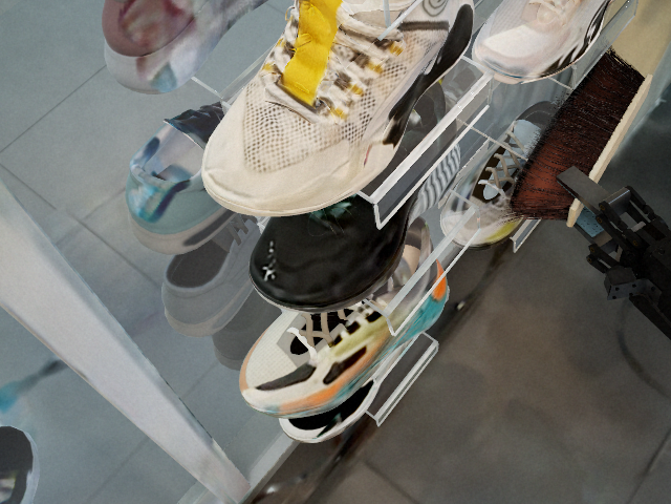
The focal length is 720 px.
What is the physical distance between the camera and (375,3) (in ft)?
1.174

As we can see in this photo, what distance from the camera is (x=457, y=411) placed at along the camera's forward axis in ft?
3.574

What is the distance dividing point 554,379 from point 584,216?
42.2cm

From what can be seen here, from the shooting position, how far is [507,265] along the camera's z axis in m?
1.200

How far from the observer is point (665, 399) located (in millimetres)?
1083

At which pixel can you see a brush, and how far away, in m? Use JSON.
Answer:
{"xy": [582, 116], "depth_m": 0.787}

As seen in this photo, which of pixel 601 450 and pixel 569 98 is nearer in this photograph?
pixel 569 98

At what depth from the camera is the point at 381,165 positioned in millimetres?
424

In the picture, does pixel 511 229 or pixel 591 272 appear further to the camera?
pixel 591 272

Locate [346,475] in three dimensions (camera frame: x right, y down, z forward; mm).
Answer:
(16, 326, 1053)

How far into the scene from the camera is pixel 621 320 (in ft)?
3.757

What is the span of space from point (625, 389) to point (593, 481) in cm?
15.2

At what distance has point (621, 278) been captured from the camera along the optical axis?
2.234 feet

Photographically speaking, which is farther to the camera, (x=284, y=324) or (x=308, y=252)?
(x=284, y=324)

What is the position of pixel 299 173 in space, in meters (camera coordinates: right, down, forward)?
(-0.020, -0.042, 0.391)

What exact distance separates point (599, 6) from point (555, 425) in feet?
2.104

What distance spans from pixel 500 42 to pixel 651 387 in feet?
2.237

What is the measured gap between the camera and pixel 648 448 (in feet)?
3.447
